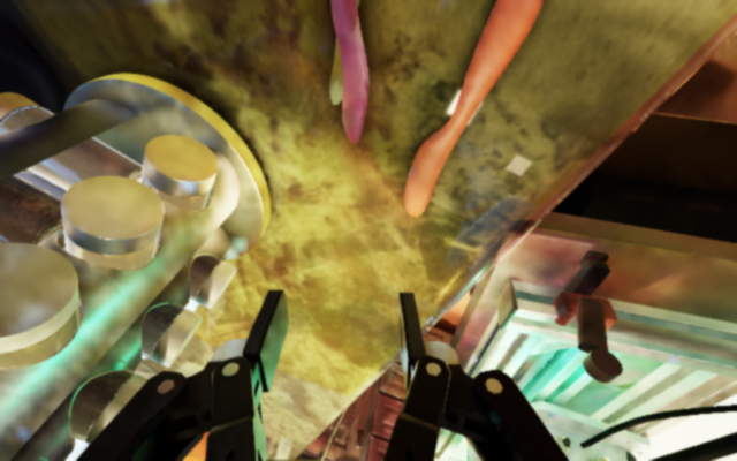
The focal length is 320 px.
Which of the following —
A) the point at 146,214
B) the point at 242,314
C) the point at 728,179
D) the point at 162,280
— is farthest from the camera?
the point at 728,179

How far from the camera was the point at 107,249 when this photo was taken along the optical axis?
0.162 meters

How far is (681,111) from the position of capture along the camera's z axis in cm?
96.9

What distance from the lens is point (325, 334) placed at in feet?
1.463

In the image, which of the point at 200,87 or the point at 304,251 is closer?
the point at 200,87

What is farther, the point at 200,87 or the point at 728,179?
the point at 728,179

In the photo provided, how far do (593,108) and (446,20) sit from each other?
0.110 metres

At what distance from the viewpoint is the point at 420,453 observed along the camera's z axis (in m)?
0.081

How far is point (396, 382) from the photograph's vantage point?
142.4cm

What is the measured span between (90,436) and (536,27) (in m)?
0.359

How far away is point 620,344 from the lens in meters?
0.302

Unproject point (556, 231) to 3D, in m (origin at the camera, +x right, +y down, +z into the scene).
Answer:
(0.166, 0.001, 0.281)

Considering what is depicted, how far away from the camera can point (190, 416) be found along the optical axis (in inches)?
4.16

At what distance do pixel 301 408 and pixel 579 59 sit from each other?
701mm

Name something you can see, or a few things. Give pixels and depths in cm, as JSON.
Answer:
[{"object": "pale utensil", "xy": [336, 92], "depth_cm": 22.7}, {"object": "orange knife", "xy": [420, 187], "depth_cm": 25.9}]

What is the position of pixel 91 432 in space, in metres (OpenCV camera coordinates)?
(-0.167, 0.122, 0.192)

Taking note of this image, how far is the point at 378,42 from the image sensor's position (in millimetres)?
205

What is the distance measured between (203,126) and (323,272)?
189 millimetres
